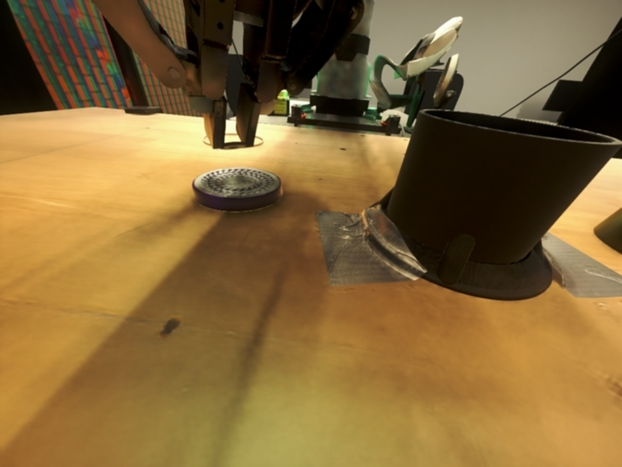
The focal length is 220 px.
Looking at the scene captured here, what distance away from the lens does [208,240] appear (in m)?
0.122

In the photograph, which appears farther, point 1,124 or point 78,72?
point 78,72

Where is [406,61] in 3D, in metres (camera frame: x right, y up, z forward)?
(0.257, 0.463, 0.598)

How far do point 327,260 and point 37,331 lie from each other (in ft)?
0.362

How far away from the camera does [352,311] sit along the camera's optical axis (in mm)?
91

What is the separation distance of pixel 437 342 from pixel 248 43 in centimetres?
17.2

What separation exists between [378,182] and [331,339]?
17.3 cm

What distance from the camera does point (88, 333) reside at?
75mm

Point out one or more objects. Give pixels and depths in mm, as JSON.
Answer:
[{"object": "black holder", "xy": [482, 185], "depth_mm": 91}, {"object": "curved shell", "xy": [413, 67], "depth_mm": 506}]

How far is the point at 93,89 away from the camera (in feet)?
2.293

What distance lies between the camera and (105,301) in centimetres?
8.6

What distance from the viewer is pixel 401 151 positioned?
13.37 inches

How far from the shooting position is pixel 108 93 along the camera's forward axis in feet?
2.441

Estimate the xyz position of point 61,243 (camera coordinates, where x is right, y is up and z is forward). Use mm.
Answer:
(-125, -5, 111)

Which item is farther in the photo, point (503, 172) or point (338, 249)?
point (338, 249)

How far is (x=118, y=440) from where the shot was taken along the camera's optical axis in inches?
2.14

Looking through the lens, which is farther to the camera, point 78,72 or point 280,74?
point 78,72

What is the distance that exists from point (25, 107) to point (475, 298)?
856 millimetres
